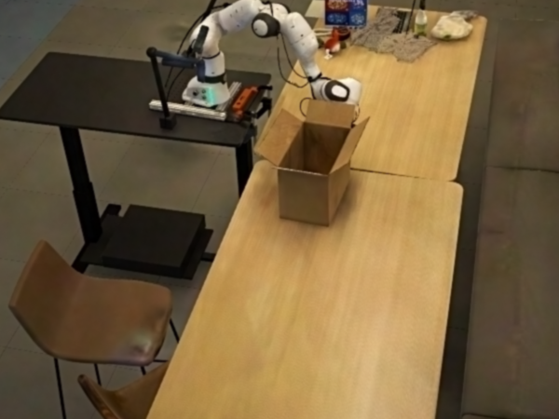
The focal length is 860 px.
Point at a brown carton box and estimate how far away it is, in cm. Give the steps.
Position in the image: (330, 121)
Edges: (285, 219), (324, 100)
Apparent span = √((324 - 285)² + (219 - 100)²) = 125 px
Actual span ≈ 52.7 cm
Distance = focal length · actual span / apparent span = 860 · 52.7 / 125 = 362.6 cm
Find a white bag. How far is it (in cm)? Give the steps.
Position in the image: (451, 29)
Edges: (432, 28), (472, 28)
Apparent span = 472 - 432 = 40 px
Actual span ≈ 21.2 cm
Distance = focal length · actual span / apparent span = 860 · 21.2 / 40 = 455.8 cm
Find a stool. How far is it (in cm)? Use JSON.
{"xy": [76, 307], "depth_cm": 351.7}
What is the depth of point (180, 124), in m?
3.913
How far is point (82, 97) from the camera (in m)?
4.119
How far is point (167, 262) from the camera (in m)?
4.548
